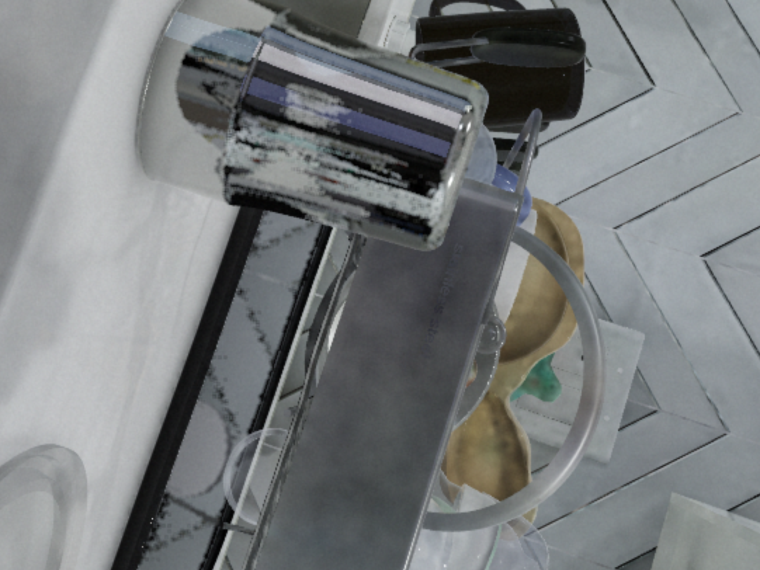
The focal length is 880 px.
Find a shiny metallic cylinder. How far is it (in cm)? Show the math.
Position in the image: (295, 104)
Edge pixels: (149, 71), (466, 172)
Apparent span = √((466 − 149)² + (172 − 71)²) = 333 px
Actual span ≈ 9.8 cm
Depth = focal length × actual span ÷ apparent span = 880 × 9.8 ÷ 333 = 25.9 cm
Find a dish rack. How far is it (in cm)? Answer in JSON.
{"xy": [364, 528], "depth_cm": 38.4}
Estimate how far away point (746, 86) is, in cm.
86.0
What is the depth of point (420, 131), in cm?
25.5
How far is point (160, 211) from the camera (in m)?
0.315
